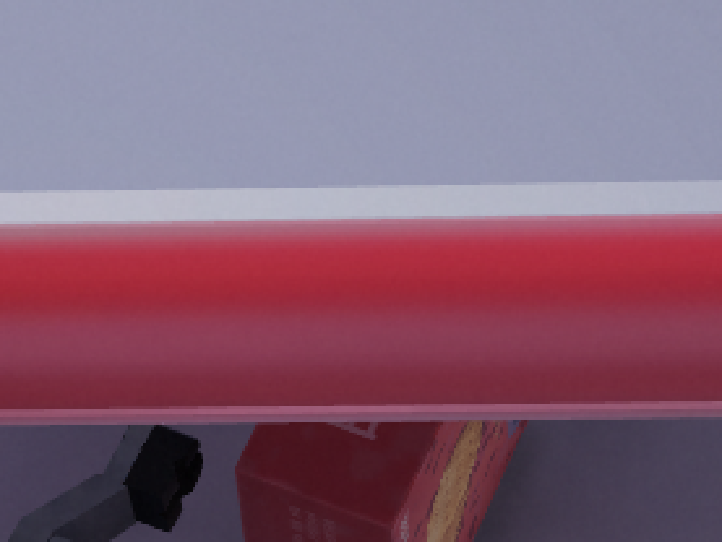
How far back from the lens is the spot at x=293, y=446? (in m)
0.719

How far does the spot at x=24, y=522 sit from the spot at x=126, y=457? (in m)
0.026

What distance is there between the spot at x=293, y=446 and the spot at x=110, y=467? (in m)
0.041

